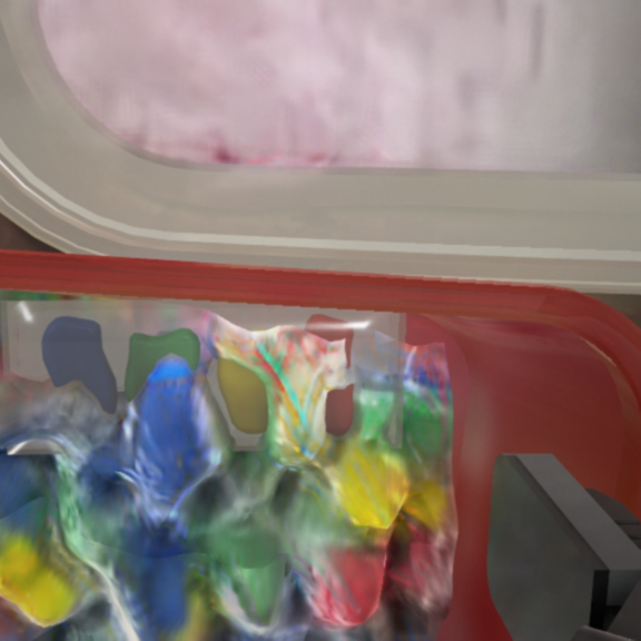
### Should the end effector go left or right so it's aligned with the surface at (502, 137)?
right

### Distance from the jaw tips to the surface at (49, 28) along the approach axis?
5.8 cm

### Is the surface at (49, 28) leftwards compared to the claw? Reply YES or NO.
YES

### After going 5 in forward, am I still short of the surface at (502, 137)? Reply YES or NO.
NO

